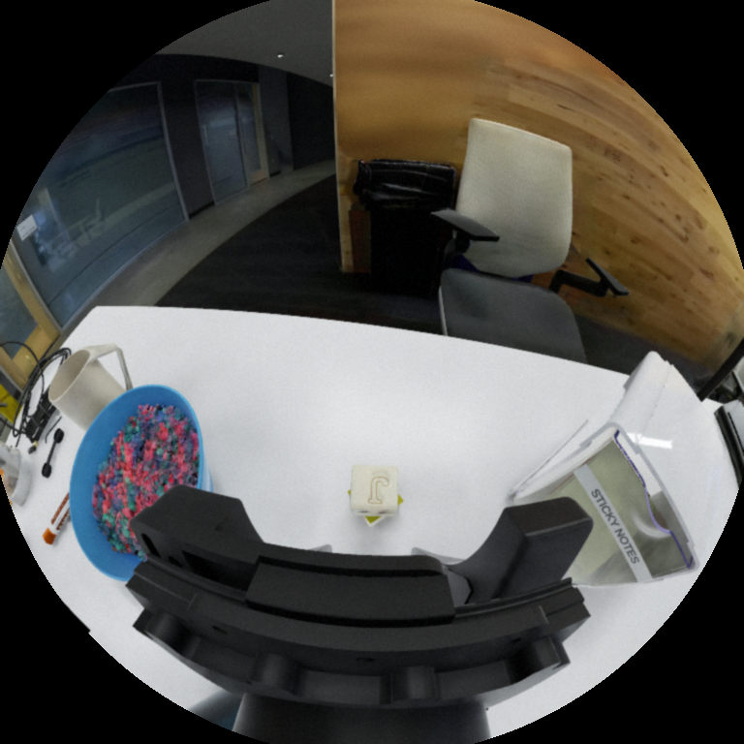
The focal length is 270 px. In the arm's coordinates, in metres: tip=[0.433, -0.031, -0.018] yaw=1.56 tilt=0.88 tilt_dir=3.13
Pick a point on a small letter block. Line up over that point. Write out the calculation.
Small letter block: pixel (367, 483)
Where the gripper would land: (371, 552)
Error right in the image ≈ -0.004 m
Error up in the image ≈ 0.043 m
Image right, in the arm's axes = (cos(yaw), sin(yaw)) = (cos(1.56), sin(1.56)) = (0.011, 1.000)
Image up, in the arm's axes = (-sin(yaw), cos(yaw)) = (-1.000, 0.011)
Move = error right * image right + error up * image up = -0.004 * (0.011, 1.000) + 0.043 * (-1.000, 0.011) = (-0.043, -0.004) m
Target = tip + move = (0.433, -0.031) + (-0.043, -0.004) = (0.390, -0.035) m
Distance to move = sqrt((-0.043)^2 + (-0.004)^2) = 0.043 m
Lined up before moving (within 0.02 m)? 0.043 >= 0.02, so no
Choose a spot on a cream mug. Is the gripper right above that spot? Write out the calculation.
Cream mug: pixel (81, 377)
Where the gripper would land: (371, 552)
Error right in the image ≈ -0.298 m
Error up in the image ≈ 0.081 m
Image right, in the arm's axes = (cos(yaw), sin(yaw)) = (cos(1.56), sin(1.56)) = (0.011, 1.000)
Image up, in the arm's axes = (-sin(yaw), cos(yaw)) = (-1.000, 0.011)
Move = error right * image right + error up * image up = -0.298 * (0.011, 1.000) + 0.081 * (-1.000, 0.011) = (-0.084, -0.297) m
Target = tip + move = (0.433, -0.031) + (-0.084, -0.297) = (0.349, -0.328) m
Distance to move = sqrt((-0.084)^2 + (-0.297)^2) = 0.309 m
Lined up (within 0.02 m)? 0.309 >= 0.02, so no
